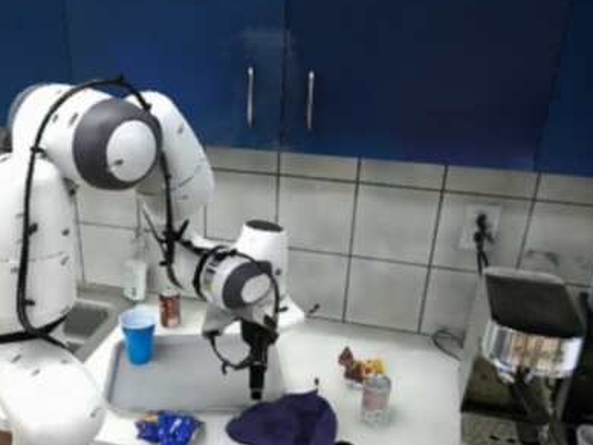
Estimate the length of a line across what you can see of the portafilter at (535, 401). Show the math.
Actual size ≈ 11.0 cm
Endpoints: (513, 371), (550, 421)
Size in pixels = √((550 - 513)² + (421 - 371)²) = 62 px
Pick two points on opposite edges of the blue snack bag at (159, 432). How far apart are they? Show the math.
Actual size ≈ 11.9 cm
Endpoints: (139, 432), (198, 432)
Size in pixels = 198 - 139 = 59 px
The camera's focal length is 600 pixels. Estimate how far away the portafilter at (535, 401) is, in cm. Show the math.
Distance from the camera = focal length · actual size / size in pixels = 600 · 11.0 / 62 = 106.5 cm
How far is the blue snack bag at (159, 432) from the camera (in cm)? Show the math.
Distance from the camera = focal length · actual size / size in pixels = 600 · 11.9 / 59 = 121.0 cm
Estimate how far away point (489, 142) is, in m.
1.032
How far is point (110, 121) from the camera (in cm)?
64.0
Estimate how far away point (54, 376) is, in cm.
71.8
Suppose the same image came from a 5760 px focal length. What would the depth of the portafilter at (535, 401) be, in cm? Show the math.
Distance from the camera = focal length · actual size / size in pixels = 5760 · 11.0 / 62 = 1021.9 cm
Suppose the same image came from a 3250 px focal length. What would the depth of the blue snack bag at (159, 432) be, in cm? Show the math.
Distance from the camera = focal length · actual size / size in pixels = 3250 · 11.9 / 59 = 655.5 cm
